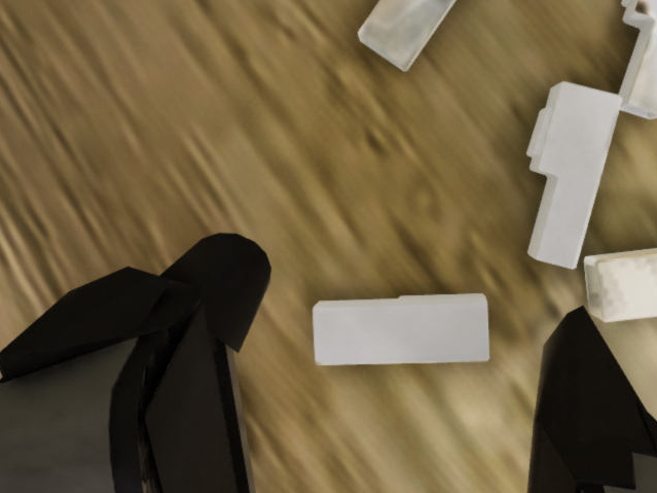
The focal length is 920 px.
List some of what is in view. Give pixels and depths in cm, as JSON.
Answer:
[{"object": "white plastic connector", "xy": [347, 344], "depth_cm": 13.6}]

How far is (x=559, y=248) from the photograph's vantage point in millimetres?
132

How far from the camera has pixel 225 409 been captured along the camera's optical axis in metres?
0.107

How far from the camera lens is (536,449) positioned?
110mm

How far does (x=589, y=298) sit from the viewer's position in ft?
0.459

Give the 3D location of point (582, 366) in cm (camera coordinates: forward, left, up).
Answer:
(11.3, -3.1, -1.5)

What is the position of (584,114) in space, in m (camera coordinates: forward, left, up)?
(0.131, -0.037, 0.019)

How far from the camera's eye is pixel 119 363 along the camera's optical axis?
8.8 cm

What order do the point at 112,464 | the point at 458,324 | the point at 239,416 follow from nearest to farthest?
the point at 112,464, the point at 239,416, the point at 458,324

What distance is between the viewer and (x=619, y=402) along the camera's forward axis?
108 millimetres

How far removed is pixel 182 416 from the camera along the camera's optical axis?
94 mm

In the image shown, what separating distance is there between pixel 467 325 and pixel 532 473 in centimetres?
2.7

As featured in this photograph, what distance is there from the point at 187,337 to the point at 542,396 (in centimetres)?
4.5

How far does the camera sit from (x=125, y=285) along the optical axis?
0.095 m

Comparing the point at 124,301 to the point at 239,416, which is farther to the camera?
the point at 239,416

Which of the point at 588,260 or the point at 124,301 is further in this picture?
the point at 588,260
